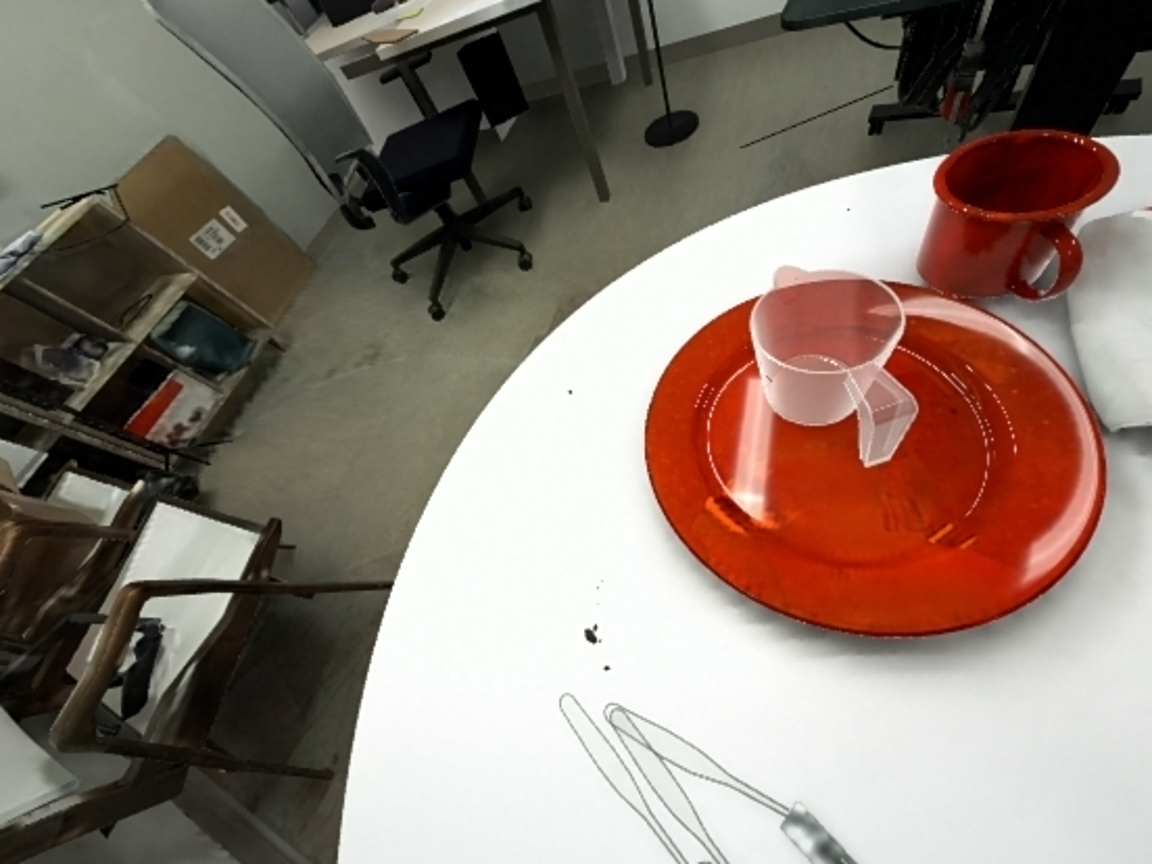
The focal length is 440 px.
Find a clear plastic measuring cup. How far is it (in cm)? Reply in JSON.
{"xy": [837, 334], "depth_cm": 32.0}
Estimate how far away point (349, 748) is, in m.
1.06
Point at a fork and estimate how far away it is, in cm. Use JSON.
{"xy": [796, 827], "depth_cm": 23.0}
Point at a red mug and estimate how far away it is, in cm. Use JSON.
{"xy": [1032, 195], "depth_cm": 33.0}
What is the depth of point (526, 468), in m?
0.41
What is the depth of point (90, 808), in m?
0.69
